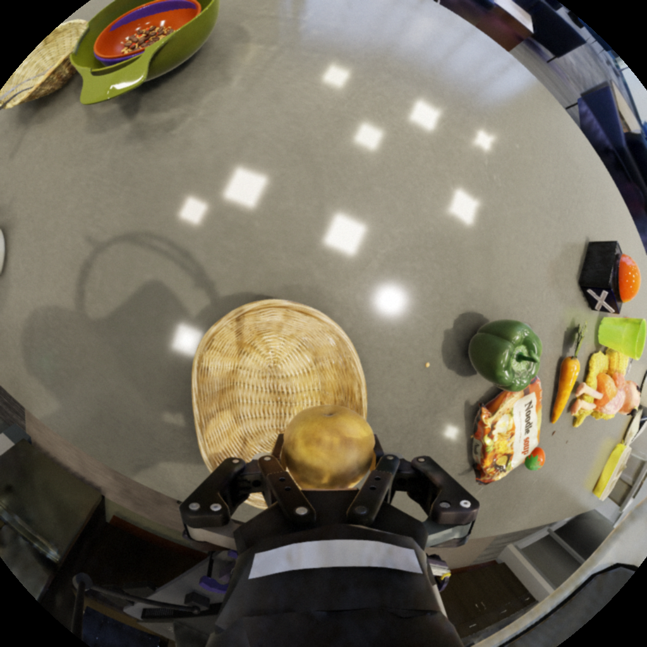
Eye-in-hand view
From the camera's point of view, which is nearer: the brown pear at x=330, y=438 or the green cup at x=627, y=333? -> the brown pear
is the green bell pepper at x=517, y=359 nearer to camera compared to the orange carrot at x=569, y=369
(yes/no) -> yes
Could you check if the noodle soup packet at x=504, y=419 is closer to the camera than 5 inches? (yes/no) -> no
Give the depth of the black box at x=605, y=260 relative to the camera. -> 12 inches
